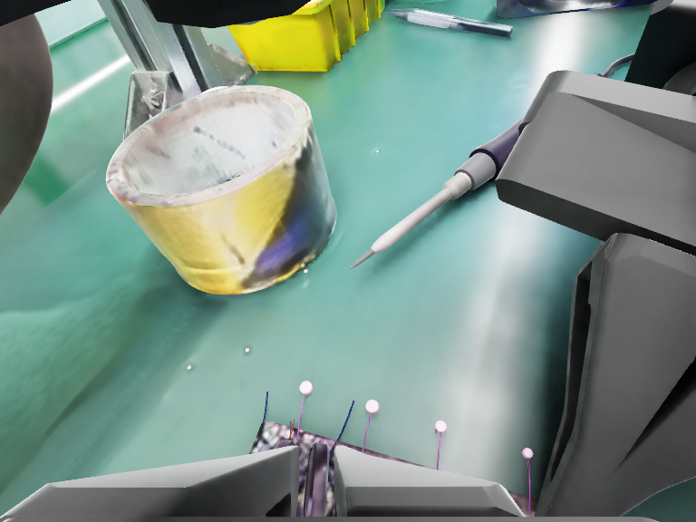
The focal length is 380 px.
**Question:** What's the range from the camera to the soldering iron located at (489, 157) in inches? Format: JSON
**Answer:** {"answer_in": 7.3}

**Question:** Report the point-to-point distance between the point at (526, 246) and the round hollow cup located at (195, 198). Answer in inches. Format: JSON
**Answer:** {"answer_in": 5.5}

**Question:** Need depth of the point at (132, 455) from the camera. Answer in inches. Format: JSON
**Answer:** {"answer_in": 5.4}

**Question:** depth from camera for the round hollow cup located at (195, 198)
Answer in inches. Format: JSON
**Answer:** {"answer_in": 5.3}

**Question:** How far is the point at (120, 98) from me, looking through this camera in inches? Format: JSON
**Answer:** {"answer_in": 14.4}

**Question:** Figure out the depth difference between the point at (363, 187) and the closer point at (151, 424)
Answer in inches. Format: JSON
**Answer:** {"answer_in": 2.8}

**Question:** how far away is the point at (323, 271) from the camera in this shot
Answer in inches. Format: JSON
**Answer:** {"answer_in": 7.0}

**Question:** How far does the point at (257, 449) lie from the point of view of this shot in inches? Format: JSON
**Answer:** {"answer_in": 5.1}

